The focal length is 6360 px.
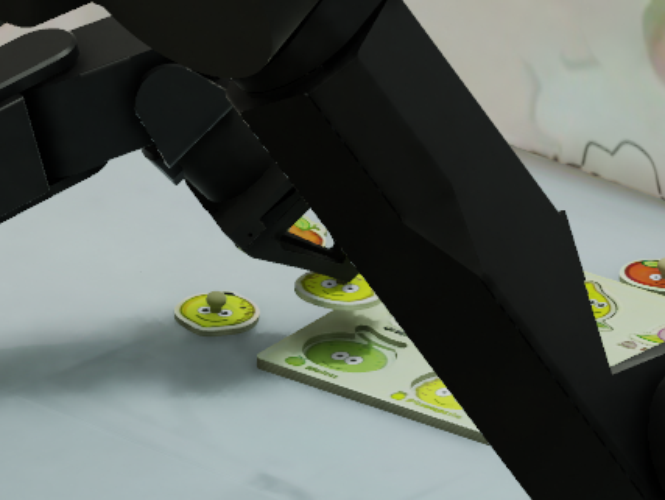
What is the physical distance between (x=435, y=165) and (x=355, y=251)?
0.064 m

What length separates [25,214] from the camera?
12.494 feet

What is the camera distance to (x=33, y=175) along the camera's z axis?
3511 mm

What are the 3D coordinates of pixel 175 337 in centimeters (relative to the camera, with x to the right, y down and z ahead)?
(-9.0, 5.0, 365.8)

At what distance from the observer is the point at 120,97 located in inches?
138.52

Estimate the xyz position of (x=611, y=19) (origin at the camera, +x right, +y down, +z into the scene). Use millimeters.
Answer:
(167, -138, 3812)

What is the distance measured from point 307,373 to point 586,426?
1.746ft

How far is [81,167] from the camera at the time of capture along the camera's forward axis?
11.577ft

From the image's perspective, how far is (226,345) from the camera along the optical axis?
365.2 cm

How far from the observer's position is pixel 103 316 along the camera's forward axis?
3.679 metres

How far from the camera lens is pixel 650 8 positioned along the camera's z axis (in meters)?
3.786

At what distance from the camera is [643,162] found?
3.870 meters

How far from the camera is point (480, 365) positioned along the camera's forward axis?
10.144 feet

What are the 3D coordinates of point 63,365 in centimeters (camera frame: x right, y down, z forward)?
(-15.3, 6.5, 361.7)
